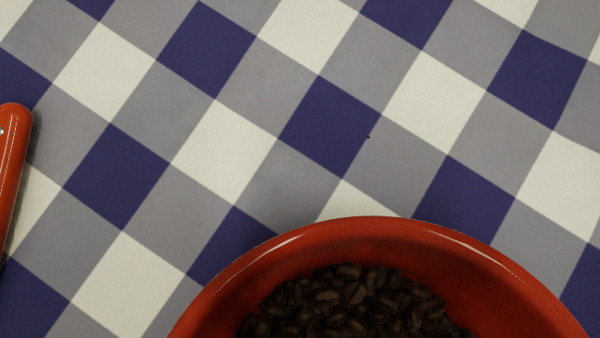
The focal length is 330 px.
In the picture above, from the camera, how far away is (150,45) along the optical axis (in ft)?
0.605

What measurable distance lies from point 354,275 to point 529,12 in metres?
0.176

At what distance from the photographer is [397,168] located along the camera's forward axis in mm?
174

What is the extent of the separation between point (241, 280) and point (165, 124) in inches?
4.15

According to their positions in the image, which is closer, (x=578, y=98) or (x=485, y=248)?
(x=485, y=248)

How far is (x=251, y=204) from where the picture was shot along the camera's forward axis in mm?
170

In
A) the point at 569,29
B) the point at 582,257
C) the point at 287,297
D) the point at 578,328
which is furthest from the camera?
the point at 569,29

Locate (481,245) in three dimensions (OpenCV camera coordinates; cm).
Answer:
(6.2, 2.6, 11.3)

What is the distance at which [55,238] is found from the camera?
166 mm

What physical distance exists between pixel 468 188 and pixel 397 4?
11.0 centimetres

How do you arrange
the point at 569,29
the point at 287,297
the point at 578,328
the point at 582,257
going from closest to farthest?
the point at 578,328
the point at 287,297
the point at 582,257
the point at 569,29

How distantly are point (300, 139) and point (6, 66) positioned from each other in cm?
17.2

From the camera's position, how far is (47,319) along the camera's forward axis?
0.524 feet

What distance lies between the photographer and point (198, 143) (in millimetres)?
175

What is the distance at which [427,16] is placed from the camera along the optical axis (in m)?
0.189

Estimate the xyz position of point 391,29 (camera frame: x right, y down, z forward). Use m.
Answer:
(0.051, -0.078, 0.187)

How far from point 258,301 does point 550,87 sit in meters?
0.189

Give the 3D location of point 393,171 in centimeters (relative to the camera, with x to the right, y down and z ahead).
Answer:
(4.9, 0.1, 17.4)

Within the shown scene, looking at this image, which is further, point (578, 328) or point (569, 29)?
point (569, 29)

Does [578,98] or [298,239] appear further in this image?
[578,98]

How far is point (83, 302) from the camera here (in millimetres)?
161

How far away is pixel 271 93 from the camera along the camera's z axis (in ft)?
0.592

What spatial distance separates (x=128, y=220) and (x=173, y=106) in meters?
0.066
